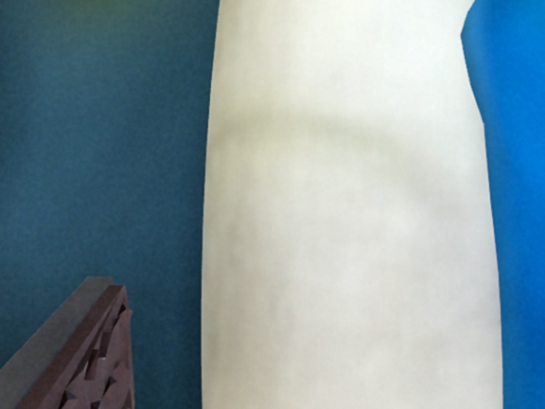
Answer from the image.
In the tool frame, the spot at pixel (229, 300) is offset from the fingertips by 24 mm left, 2 mm up and 9 mm forward.
The separation between the fingertips and the spot at pixel (62, 77) measures 106 mm.
